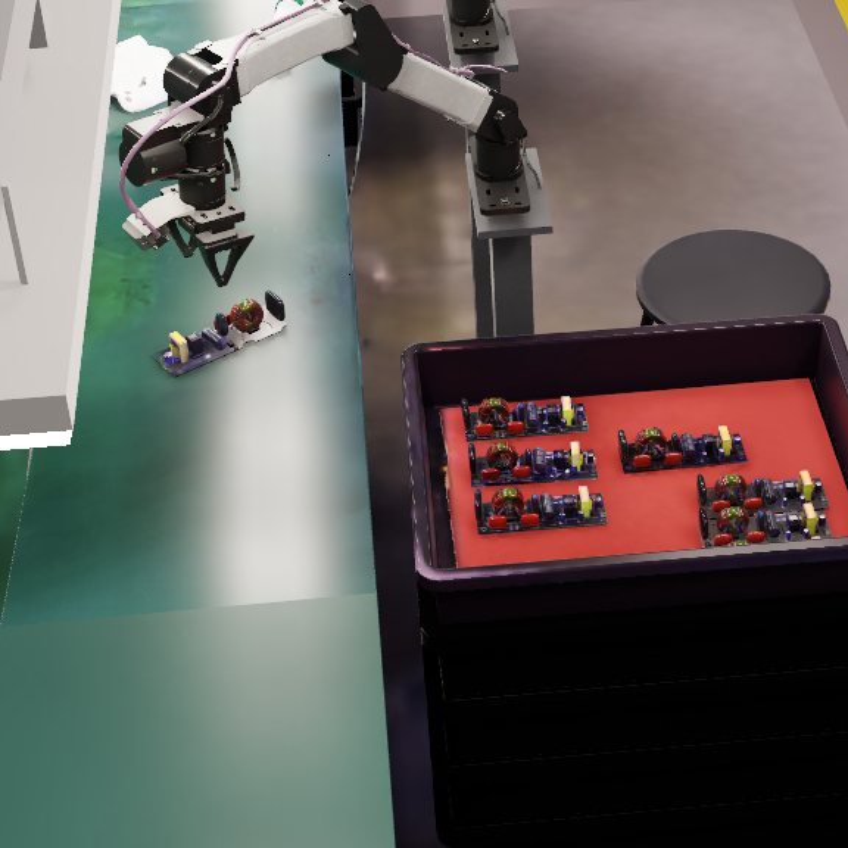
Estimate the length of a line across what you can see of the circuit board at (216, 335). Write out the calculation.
Real size ≈ 17.6 cm
Opposite edges: (157, 362), (283, 306)
Size in the image = sqrt((283 - 157)^2 + (362 - 306)^2) = 138 px
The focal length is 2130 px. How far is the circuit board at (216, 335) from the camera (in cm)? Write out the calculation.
Distance = focal length * real size / size in the image = 2130 * 17.6 / 138 = 271.7 cm
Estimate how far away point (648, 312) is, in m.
3.333
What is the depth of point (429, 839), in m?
3.070
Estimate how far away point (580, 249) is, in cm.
425.8
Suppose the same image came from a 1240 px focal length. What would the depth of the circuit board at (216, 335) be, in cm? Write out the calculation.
Distance = focal length * real size / size in the image = 1240 * 17.6 / 138 = 158.1 cm
